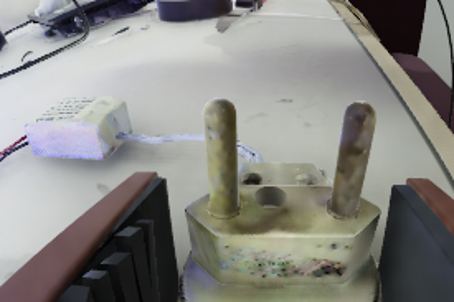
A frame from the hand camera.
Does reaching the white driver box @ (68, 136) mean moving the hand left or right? left
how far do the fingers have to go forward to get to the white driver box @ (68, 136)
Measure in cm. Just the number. 5.8
